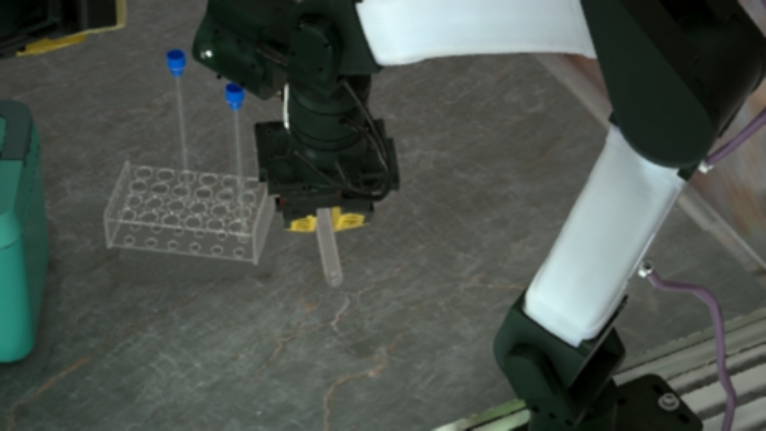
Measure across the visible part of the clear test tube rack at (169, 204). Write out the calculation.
Real size ≈ 13.6 cm
Edge pixels: (109, 203), (269, 225)
Size in pixels = √((269 − 109)² + (225 − 203)²) = 162 px
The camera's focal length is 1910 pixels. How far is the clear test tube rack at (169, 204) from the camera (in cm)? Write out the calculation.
Depth = focal length × real size / size in pixels = 1910 × 13.6 / 162 = 160.3 cm
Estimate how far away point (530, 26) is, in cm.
118.0
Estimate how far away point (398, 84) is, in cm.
180.3
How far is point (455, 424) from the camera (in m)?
1.472
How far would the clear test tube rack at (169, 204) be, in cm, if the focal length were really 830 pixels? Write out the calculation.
Depth = focal length × real size / size in pixels = 830 × 13.6 / 162 = 69.7 cm
